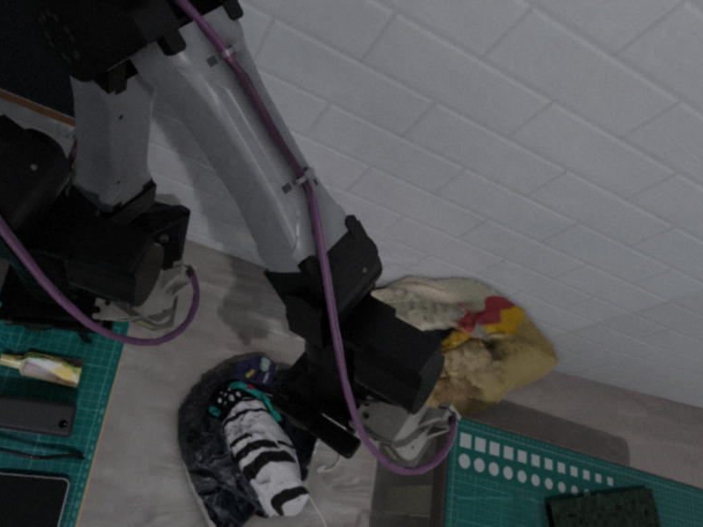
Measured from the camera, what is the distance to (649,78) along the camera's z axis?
55.2 centimetres

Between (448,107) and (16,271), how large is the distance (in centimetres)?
45.4

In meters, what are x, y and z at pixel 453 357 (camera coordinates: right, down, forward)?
(0.196, 0.180, 1.099)

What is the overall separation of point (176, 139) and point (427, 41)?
0.383m

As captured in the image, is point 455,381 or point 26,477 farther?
point 455,381

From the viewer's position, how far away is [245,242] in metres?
1.026

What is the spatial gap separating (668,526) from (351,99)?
0.912 m

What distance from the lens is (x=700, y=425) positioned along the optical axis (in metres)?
1.548

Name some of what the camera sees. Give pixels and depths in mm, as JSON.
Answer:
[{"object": "small squeeze tube", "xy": [40, 368], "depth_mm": 636}, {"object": "dark grey rectangular box", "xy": [58, 419], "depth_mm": 596}]

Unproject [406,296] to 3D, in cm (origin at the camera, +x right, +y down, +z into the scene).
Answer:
(10.4, 6.3, 107.7)

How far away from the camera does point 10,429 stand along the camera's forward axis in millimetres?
579

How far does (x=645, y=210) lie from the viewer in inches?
29.21

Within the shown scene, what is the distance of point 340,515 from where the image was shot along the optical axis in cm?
100.5

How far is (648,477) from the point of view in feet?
3.310

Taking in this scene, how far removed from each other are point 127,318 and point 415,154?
38.7cm

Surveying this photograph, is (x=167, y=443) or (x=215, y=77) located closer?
(x=215, y=77)

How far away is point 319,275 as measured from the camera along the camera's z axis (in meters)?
0.422

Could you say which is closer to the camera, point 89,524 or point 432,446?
point 89,524
